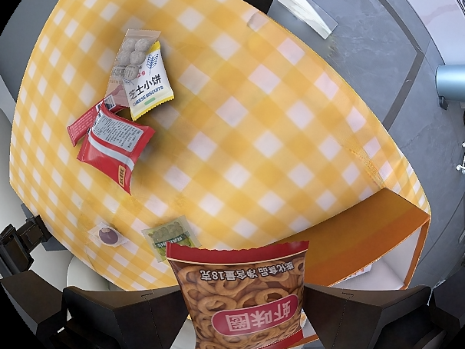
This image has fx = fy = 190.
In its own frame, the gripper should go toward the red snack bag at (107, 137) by 16 cm to the left and 12 cm up.
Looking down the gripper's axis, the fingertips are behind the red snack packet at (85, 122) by 7 cm.
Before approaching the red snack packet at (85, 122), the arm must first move 21 cm to the left and 14 cm up.
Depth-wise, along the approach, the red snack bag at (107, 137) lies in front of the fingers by 6 cm.
